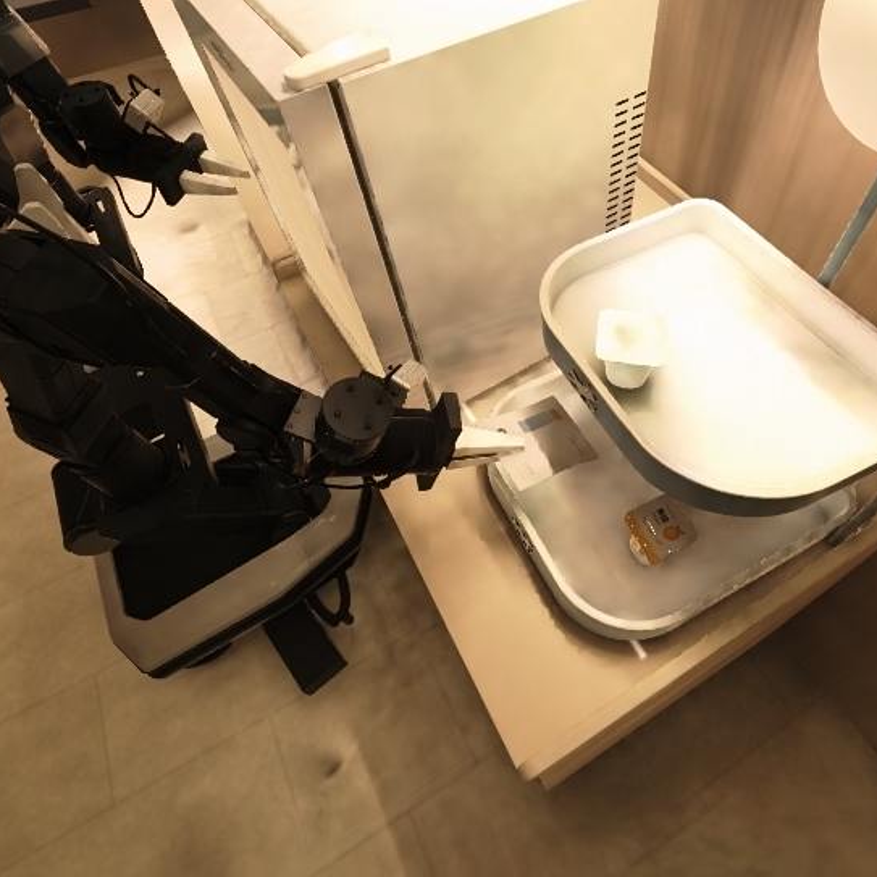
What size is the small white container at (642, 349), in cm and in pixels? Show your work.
True size: about 7.1 cm
Opposite edges: (631, 311), (631, 387)
Apparent size = 387 - 311 = 76 px
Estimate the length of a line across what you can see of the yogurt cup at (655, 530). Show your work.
True size: about 7.9 cm
Opposite edges: (630, 545), (687, 512)
Apparent size = sqrt((687 - 630)^2 + (545 - 512)^2) = 66 px
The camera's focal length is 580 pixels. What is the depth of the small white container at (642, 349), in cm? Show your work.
Depth = focal length * true size / apparent size = 580 * 7.1 / 76 = 54.2 cm
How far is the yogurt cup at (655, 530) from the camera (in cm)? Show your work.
Depth = focal length * true size / apparent size = 580 * 7.9 / 66 = 69.4 cm
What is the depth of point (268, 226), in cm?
106.0
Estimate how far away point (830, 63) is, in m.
0.40
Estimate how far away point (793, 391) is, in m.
0.55
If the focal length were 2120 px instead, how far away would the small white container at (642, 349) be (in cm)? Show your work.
Depth = focal length * true size / apparent size = 2120 * 7.1 / 76 = 198.1 cm
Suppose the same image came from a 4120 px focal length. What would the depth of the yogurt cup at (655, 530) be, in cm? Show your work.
Depth = focal length * true size / apparent size = 4120 * 7.9 / 66 = 493.2 cm
